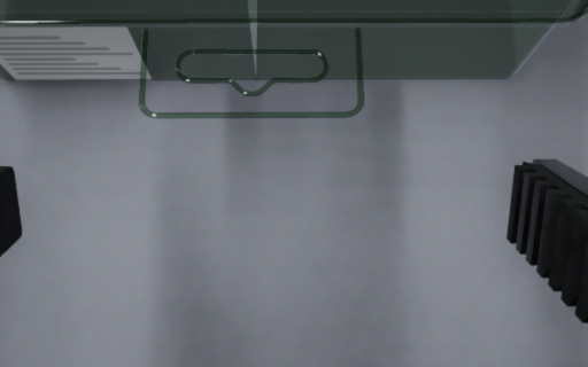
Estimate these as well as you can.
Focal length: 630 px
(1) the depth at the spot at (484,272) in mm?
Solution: 141
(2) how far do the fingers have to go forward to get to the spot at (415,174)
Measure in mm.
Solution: 48
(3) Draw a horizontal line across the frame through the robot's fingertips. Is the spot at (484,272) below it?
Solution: yes
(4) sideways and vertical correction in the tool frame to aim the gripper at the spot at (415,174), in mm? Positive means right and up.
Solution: (33, -10)
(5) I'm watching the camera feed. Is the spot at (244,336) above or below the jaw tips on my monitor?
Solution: below
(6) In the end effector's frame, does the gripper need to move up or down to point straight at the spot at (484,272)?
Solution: down
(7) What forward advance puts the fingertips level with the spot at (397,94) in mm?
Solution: 59
